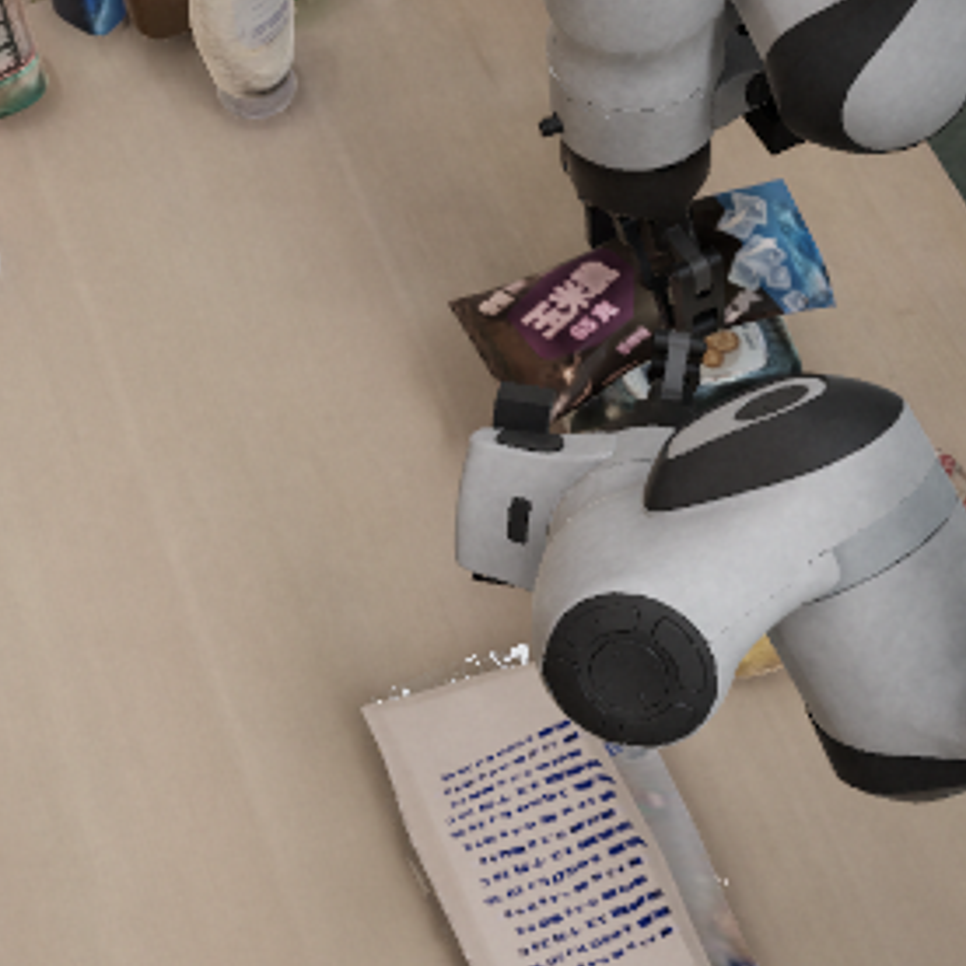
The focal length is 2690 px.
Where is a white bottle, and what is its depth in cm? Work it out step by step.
Position in the image: (239, 12)
Edges: (189, 3), (293, 3)
Size in the image = 293 - 189 = 104 px
Physical size ~ 6.7 cm
Distance from the camera = focal length * physical size / size in the image = 2690 * 6.7 / 104 = 173.3 cm
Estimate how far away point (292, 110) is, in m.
1.728
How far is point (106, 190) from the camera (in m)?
1.709
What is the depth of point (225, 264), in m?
1.663
